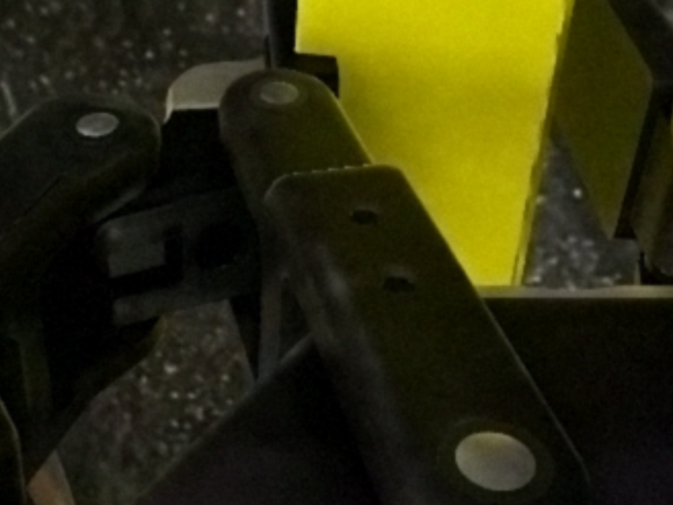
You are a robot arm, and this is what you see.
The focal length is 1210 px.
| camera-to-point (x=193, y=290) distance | 12.6 centimetres |
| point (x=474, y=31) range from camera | 13.2 centimetres |
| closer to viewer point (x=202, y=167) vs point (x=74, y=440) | point (x=202, y=167) |
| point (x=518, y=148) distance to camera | 13.9 centimetres |
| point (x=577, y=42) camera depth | 16.3 centimetres |
